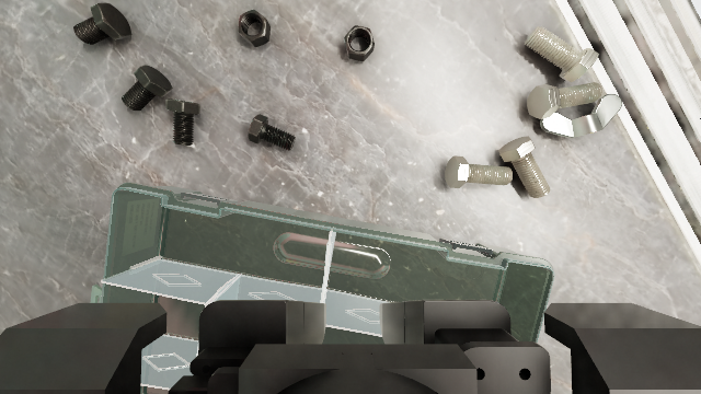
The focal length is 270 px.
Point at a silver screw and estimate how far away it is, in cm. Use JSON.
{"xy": [560, 50], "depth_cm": 20.0}
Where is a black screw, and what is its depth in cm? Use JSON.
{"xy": [103, 15], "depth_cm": 19.6}
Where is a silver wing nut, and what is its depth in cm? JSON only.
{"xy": [575, 130], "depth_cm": 20.7}
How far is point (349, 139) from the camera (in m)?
0.223
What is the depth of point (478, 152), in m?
0.224
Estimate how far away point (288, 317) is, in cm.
9.3
